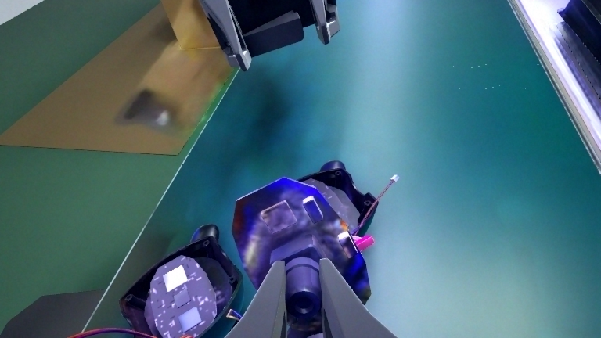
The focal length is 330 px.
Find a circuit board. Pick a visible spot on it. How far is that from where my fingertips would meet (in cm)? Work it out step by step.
Where the fingertips would meet: pixel (302, 274), depth ≈ 10.8 cm
Circuit board: pixel (175, 308), depth ≈ 22.5 cm
Ahead = object depth - fingertip depth = 22.5 - 10.8 = 11.7 cm
Right of the fingertips ≈ -8.6 cm
Down from the fingertips ≈ 6.1 cm
Straight-line distance = √(ahead² + right² + down²) = √(11.7² + (-8.6)² + 6.1²) = 15.7 cm
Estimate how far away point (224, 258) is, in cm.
25.1
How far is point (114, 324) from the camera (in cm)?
25.5
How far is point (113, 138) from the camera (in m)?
1.734
